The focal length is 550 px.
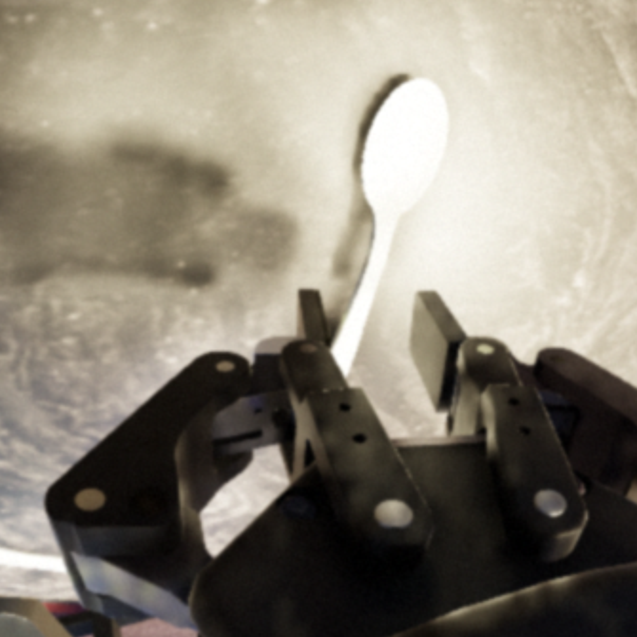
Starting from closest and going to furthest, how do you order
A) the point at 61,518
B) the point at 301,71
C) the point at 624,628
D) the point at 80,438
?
1. the point at 624,628
2. the point at 61,518
3. the point at 301,71
4. the point at 80,438

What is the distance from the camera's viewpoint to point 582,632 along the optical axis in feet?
0.120

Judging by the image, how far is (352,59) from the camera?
176 millimetres

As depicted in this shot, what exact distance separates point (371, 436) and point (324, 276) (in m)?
0.124

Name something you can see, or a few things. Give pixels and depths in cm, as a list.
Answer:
- spoon (413, 103): 18.6 cm
- white plastic knife (40, 561): 21.7 cm

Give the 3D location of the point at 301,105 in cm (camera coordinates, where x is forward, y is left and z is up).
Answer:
(17.7, 0.5, 7.2)

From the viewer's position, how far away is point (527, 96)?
0.209m

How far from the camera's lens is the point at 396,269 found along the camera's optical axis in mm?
220

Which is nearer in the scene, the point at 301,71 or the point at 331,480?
the point at 331,480

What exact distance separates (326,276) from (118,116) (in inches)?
3.81

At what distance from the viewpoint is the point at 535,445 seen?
89mm

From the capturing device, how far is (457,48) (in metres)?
0.188

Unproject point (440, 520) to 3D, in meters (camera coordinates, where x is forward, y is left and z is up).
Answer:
(0.083, -0.020, -0.032)

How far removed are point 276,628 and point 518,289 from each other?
0.725 feet

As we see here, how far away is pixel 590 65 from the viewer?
0.215 m

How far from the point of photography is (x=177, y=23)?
15.0cm

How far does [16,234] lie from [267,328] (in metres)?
0.099

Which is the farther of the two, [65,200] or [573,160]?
[573,160]
